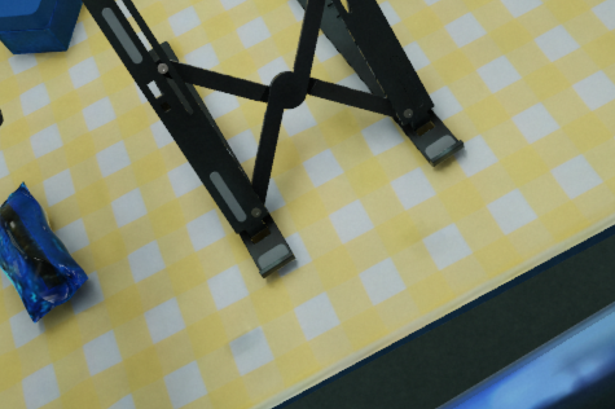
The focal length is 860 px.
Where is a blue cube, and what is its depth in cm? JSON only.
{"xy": [40, 21], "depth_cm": 80.4}
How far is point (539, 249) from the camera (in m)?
0.609
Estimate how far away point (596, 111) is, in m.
0.655
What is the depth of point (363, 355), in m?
0.601
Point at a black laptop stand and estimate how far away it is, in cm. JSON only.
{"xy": [245, 205], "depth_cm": 65.0}
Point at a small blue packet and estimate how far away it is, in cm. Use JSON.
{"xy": [17, 238], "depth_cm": 69.1}
